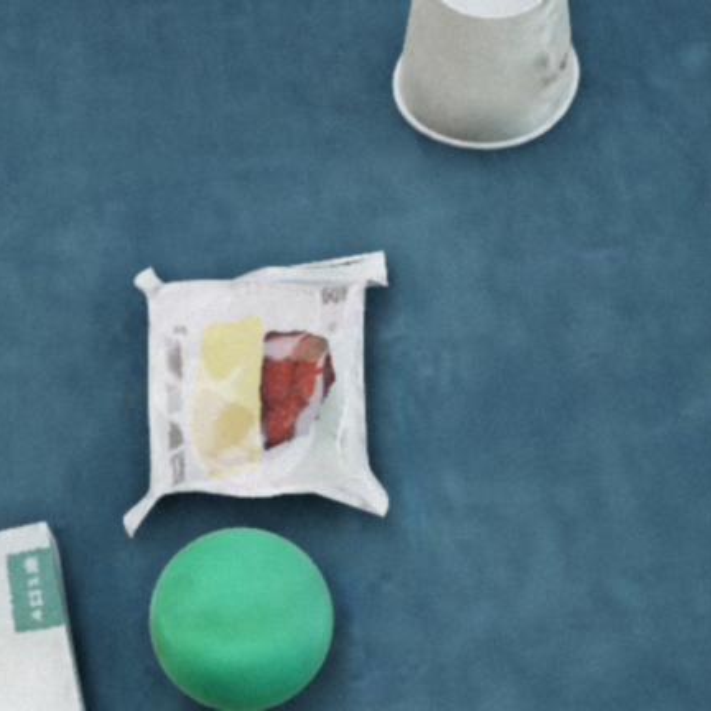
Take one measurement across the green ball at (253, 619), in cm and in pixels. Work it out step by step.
Real size ≈ 6.1 cm
Endpoints: (150, 619), (332, 619)
Size in pixels = 332 - 150 = 182 px
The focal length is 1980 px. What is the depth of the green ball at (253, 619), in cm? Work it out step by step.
Distance = focal length × real size / size in pixels = 1980 × 6.1 / 182 = 66.4 cm
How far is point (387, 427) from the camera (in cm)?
73.5
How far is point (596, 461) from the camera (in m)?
0.724
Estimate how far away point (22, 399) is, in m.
0.748
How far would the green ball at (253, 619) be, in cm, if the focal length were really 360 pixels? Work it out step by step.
Distance = focal length × real size / size in pixels = 360 × 6.1 / 182 = 12.1 cm
